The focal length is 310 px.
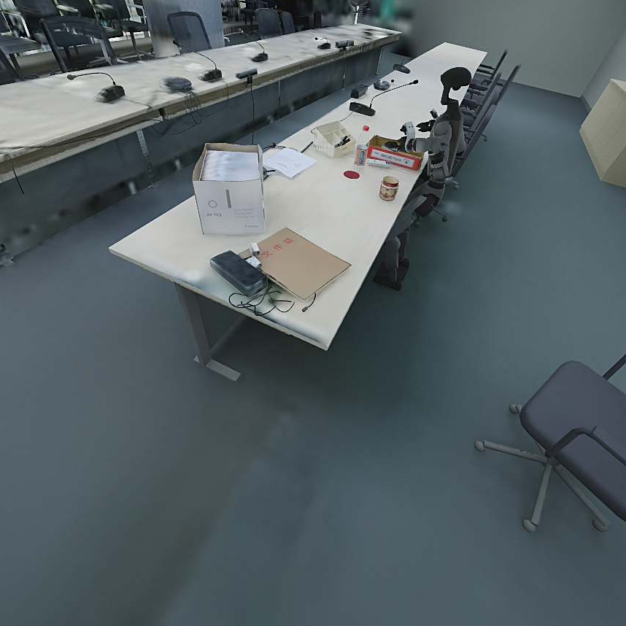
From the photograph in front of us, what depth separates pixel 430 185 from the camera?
172.0 centimetres

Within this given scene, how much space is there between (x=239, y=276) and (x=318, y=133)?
3.959 ft

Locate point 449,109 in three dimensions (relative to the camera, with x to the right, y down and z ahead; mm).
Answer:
(659, -987, 1442)

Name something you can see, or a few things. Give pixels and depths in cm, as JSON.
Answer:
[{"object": "brown document envelope", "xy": [295, 265], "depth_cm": 112.9}, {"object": "black oblong case", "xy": [246, 271], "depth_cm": 104.6}, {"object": "white cardboard box", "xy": [226, 213], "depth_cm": 116.1}, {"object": "white paper sheet", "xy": [295, 163], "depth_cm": 167.0}, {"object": "beige desk organiser", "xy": [324, 133], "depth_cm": 184.5}]

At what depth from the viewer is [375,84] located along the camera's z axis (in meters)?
2.872

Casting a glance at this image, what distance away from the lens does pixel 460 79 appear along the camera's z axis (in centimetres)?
133.1

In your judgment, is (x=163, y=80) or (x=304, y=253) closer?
(x=304, y=253)

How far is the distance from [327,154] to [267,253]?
98.6 cm

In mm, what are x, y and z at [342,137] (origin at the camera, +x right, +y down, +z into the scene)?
(175, -1051, 1822)

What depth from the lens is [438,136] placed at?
140.7cm

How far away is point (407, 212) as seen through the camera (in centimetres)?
175.4

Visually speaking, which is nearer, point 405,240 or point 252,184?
point 252,184

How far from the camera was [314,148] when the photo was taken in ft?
6.048

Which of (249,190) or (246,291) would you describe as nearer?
(246,291)

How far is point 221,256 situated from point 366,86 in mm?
2590

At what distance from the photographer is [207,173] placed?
114.0cm

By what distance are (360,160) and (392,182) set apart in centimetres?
26.3

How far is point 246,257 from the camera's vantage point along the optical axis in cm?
111.6
